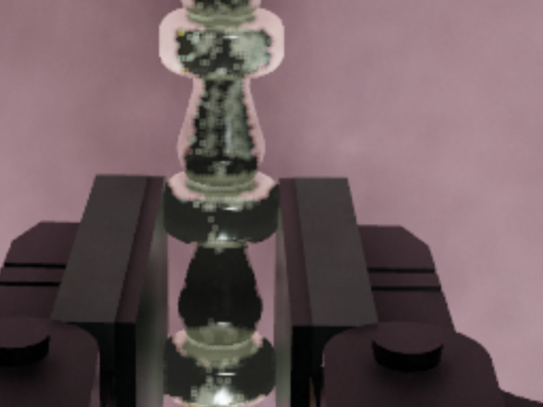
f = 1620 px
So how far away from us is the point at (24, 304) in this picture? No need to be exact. 14 cm.
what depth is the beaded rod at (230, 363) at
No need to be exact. 15 cm.
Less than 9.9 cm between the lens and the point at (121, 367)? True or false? False.
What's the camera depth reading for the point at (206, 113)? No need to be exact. 15 cm.
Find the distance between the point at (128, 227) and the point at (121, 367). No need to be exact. 2 cm.
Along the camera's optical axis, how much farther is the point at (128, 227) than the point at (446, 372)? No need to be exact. 3 cm.
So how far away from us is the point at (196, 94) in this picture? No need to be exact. 15 cm.
